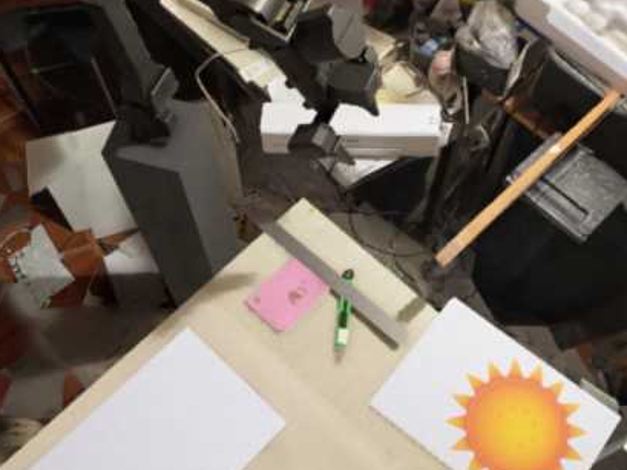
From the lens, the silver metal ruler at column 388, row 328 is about 1112mm away.
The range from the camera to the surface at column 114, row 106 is 2311mm.
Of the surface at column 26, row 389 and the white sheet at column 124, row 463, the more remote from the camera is the surface at column 26, row 389.
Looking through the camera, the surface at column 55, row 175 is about 1894mm away.
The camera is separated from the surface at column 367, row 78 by 920mm.
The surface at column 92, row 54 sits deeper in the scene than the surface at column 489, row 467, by 1377mm.
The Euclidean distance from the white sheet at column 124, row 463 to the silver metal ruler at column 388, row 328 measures 428mm.
